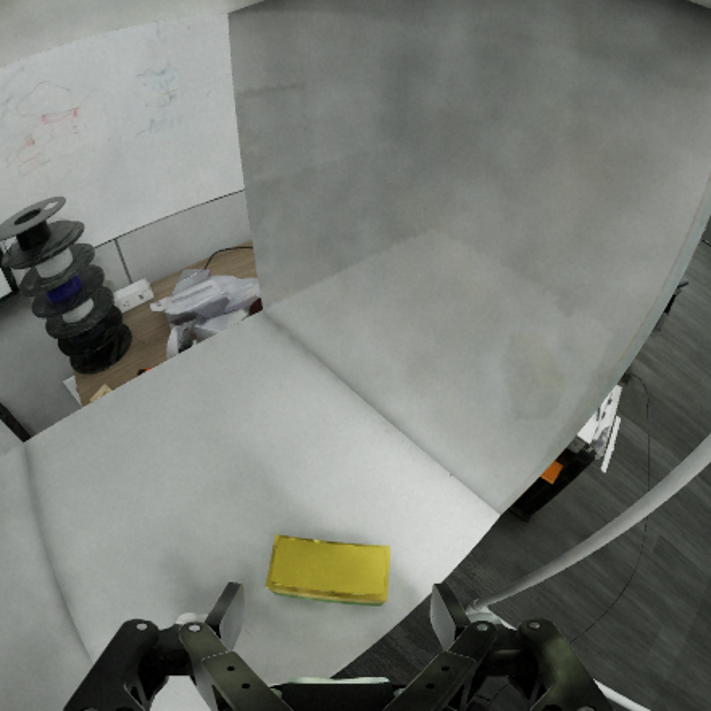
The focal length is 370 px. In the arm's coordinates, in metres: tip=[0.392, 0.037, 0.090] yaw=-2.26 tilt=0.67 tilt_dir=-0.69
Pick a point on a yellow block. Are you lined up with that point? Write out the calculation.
Yellow block: at (339, 568)
Spot straight below the gripper: (338, 594)
Offset right in the image ~ 0.001 m
Offset up in the image ~ 0.015 m
Image right, in the arm's axes = (cos(yaw), sin(yaw)) = (cos(-2.26), sin(-2.26)) = (-0.636, -0.772)
Image up, in the arm's axes = (-sin(yaw), cos(yaw)) = (0.772, -0.636)
Move = offset right * image right + offset up * image up = 0.001 * (-0.636, -0.772) + 0.015 * (0.772, -0.636) = (0.011, -0.010) m
Target = tip + move = (0.392, 0.037) + (0.011, -0.010) = (0.403, 0.027) m
Length of the move = sqrt(0.011**2 + (-0.010)**2) = 0.015 m
Lined up (within 0.02 m)? 0.015 < 0.02, so yes
